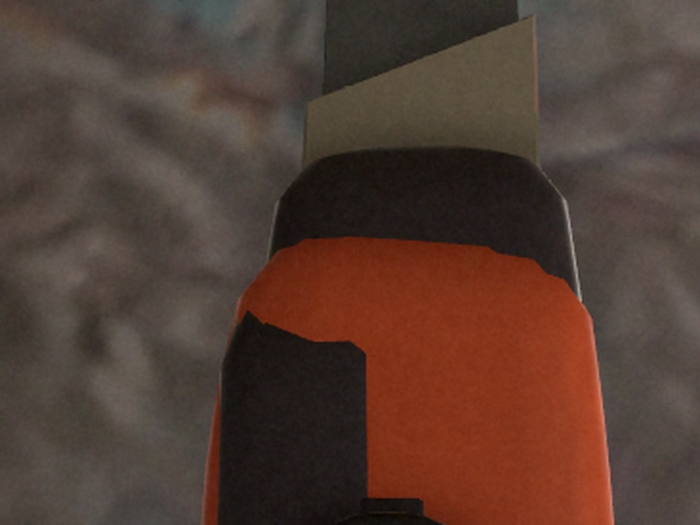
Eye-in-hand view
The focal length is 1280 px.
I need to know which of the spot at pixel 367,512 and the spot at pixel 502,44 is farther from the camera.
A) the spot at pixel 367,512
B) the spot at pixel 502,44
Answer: B
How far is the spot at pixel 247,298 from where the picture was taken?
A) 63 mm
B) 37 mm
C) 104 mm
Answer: C
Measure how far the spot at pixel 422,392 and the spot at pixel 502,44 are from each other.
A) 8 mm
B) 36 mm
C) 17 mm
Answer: B
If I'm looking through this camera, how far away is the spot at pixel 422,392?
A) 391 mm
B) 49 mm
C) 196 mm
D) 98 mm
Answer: D
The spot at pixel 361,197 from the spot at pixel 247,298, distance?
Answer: 13 mm
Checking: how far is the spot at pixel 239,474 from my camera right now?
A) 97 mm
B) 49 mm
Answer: A
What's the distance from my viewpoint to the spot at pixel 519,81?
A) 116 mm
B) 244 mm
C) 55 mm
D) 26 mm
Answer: A
